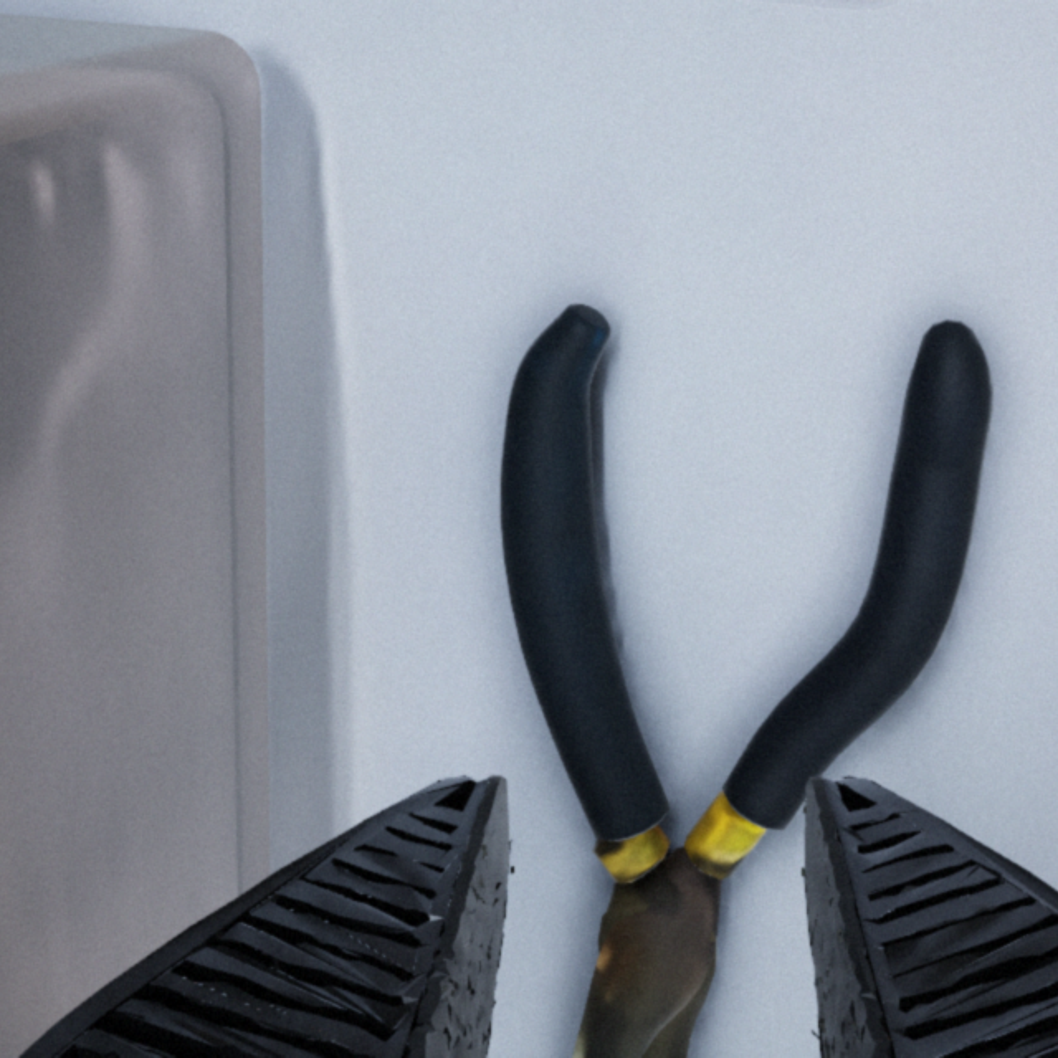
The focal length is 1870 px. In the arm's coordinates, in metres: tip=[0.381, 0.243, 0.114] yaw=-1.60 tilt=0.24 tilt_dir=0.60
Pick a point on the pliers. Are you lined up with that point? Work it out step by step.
Pliers: at (624, 1009)
Where the gripper would land: (747, 533)
Offset right in the image ≈ -0.014 m
Offset up in the image ≈ -0.062 m
Image right, in the arm's axes = (cos(yaw), sin(yaw)) = (cos(-1.60), sin(-1.60)) = (-0.029, -1.000)
Image up, in the arm's axes = (-sin(yaw), cos(yaw)) = (1.000, -0.029)
Move = offset right × image right + offset up × image up = -0.014 × (-0.029, -1.000) + (-0.062) × (1.000, -0.029) = (-0.062, 0.016) m
Goal = tip + move = (0.381, 0.243) + (-0.062, 0.016) = (0.319, 0.259) m
Length of the move = √((-0.062)² + 0.016²) = 0.064 m
Lined up (within 0.02 m)? 0.064 ≥ 0.02, so no
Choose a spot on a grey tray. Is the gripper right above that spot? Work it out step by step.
Grey tray: at (258, 95)
Where the gripper would land: (747, 533)
Offset right in the image ≈ -0.059 m
Offset up in the image ≈ 0.052 m
Image right, in the arm's axes = (cos(yaw), sin(yaw)) = (cos(-1.60), sin(-1.60)) = (-0.029, -1.000)
Image up, in the arm's axes = (-sin(yaw), cos(yaw)) = (1.000, -0.029)
Move = offset right × image right + offset up × image up = -0.059 × (-0.029, -1.000) + 0.052 × (1.000, -0.029) = (0.054, 0.057) m
Goal = tip + move = (0.381, 0.243) + (0.054, 0.057) = (0.435, 0.300) m
Length of the move = √(0.054² + 0.057²) = 0.079 m
Lined up (within 0.02 m)? 0.079 ≥ 0.02, so no
